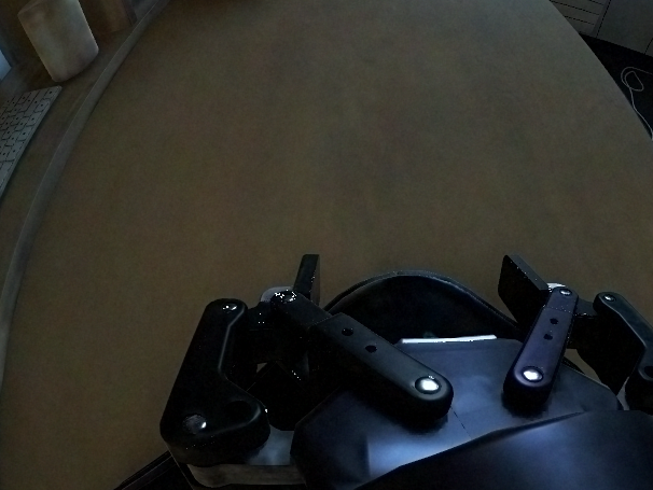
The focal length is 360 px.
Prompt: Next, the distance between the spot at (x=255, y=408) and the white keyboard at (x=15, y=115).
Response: Approximately 40.0 cm.

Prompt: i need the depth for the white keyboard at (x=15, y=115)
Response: Approximately 25.6 cm.

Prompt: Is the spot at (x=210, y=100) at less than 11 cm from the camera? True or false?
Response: False.

